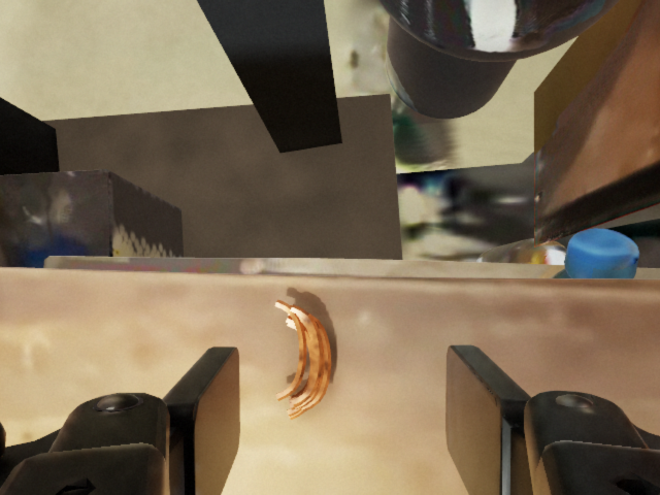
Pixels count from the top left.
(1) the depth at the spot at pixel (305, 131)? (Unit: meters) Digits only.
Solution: 0.880
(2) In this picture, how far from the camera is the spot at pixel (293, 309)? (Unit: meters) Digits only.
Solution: 0.185
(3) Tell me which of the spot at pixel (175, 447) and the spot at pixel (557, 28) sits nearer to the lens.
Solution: spot at pixel (175, 447)
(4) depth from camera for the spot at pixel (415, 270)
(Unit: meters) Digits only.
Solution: 0.518
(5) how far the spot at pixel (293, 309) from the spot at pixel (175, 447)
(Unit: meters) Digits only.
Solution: 0.115
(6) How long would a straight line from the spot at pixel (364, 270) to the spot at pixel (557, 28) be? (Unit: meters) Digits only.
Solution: 0.388
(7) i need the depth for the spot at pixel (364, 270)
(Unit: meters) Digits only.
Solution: 0.520
